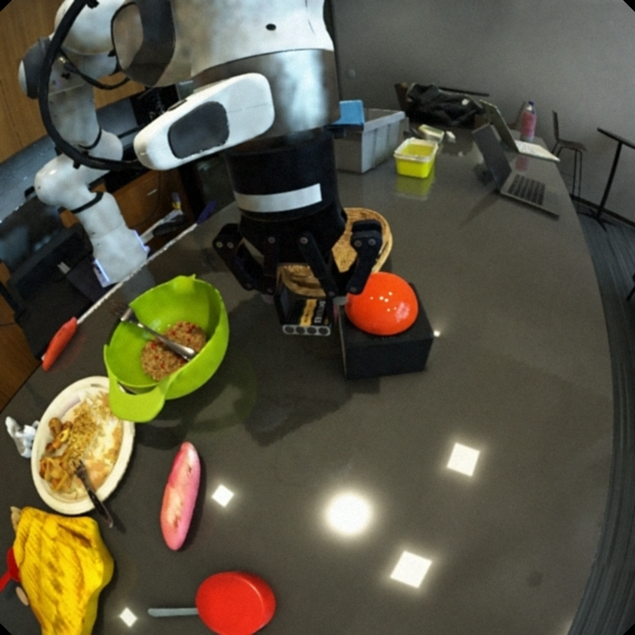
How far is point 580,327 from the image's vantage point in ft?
1.263

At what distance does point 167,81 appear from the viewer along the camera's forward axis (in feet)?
0.521

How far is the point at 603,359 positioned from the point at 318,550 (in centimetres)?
49.9

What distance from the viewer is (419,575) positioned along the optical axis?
0.211 meters

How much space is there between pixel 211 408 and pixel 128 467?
146 millimetres

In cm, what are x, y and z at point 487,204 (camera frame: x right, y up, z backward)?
(45.1, 30.0, -68.2)

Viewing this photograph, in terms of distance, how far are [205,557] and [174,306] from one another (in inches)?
14.31

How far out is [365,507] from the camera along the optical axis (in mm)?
271

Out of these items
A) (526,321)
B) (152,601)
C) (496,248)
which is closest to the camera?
(152,601)

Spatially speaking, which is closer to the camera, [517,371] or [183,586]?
[183,586]

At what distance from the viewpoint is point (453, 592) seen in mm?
190

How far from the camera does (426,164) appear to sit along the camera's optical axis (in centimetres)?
77.8

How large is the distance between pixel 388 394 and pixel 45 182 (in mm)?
808

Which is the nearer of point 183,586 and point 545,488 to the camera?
point 183,586

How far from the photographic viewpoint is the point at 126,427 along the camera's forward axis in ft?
1.093

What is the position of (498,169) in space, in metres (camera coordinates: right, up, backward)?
(0.556, 0.455, -0.739)

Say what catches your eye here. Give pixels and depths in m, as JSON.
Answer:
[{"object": "battery box", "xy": [311, 323], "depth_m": 0.280}, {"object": "black bag", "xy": [432, 100], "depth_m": 1.287}, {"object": "red domed black box", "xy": [383, 347], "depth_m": 0.333}, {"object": "red container", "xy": [236, 608], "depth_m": 0.177}, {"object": "green mixing bowl", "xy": [126, 340], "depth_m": 0.397}]

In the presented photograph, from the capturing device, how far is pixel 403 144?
87.3cm
